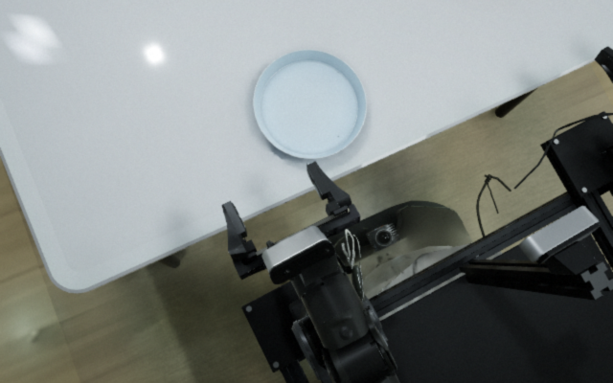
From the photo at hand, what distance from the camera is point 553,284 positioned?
0.526 m

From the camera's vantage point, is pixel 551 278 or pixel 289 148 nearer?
pixel 551 278

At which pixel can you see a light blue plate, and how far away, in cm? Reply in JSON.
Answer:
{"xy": [327, 121], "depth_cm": 71.4}

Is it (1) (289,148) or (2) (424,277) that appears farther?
(2) (424,277)

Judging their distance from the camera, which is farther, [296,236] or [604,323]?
[604,323]

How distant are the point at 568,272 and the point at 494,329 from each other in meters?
0.317

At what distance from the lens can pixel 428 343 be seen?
2.420ft

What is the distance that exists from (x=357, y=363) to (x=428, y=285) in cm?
35.0

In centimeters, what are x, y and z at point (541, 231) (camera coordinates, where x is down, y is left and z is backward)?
(4.4, -25.8, -48.7)

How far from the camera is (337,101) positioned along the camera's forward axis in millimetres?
720

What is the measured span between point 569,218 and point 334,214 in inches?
10.20

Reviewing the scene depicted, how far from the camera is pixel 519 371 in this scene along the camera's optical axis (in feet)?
2.432

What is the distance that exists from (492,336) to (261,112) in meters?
0.535

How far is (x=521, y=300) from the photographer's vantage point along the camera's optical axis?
0.759m

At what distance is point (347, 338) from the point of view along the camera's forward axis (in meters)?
0.456

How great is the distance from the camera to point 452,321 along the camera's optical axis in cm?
74.6

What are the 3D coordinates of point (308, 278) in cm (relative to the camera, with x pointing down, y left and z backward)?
(9.0, -0.2, -46.0)

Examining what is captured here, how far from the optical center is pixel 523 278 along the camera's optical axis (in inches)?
22.99
